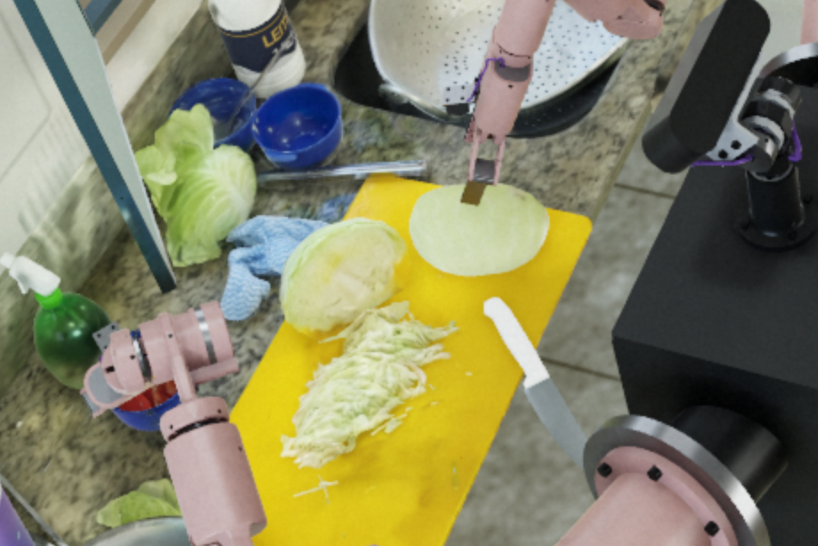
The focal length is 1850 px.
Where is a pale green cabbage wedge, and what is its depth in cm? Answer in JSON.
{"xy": [317, 273], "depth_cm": 202.6}
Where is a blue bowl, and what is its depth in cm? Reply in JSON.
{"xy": [308, 132], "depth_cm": 228.9}
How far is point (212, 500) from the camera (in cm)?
156.6
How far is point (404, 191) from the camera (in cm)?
218.7
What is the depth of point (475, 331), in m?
2.024
